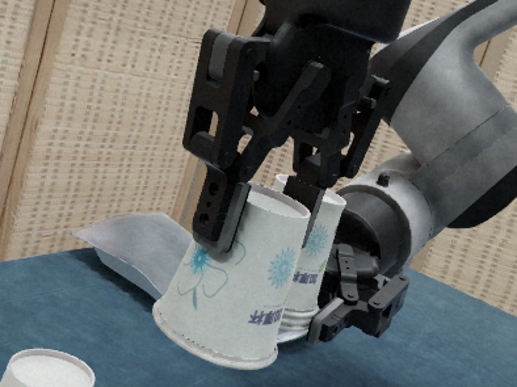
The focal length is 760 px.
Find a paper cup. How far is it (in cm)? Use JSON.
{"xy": [226, 305], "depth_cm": 38.0}
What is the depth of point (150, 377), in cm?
66.1
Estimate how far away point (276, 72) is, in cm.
35.4
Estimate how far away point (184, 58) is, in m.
1.490
